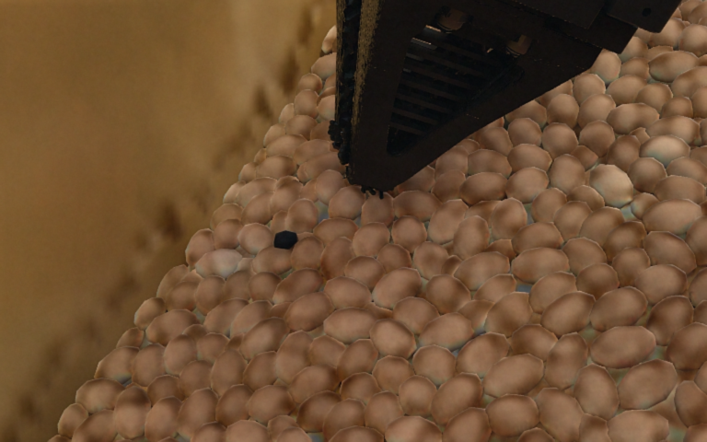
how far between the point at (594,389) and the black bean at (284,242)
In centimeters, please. 11.7 cm
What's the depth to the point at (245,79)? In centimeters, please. 37.1 cm
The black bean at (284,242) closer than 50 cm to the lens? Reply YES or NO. YES
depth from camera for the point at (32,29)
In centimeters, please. 27.5 cm
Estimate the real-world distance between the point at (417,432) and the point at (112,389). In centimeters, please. 10.3 cm
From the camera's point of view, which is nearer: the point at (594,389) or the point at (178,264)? the point at (594,389)
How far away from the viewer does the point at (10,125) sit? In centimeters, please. 27.4 cm
